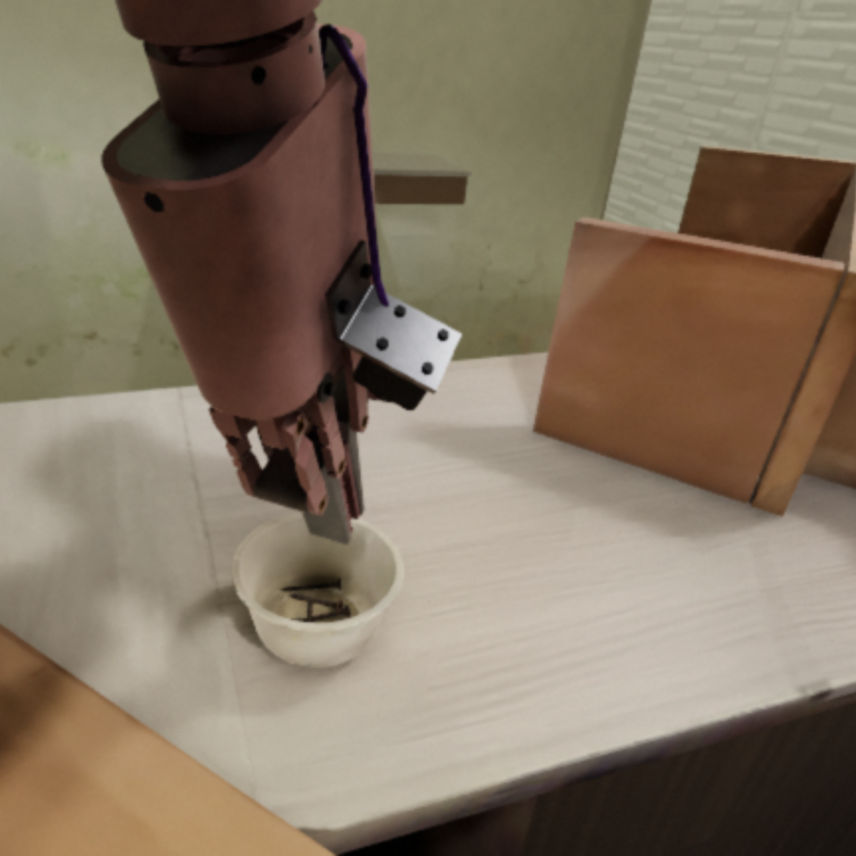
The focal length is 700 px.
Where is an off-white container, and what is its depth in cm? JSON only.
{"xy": [292, 565], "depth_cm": 41.1}
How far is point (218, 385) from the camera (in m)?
0.204
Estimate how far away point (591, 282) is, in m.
0.508
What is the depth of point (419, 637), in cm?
38.8
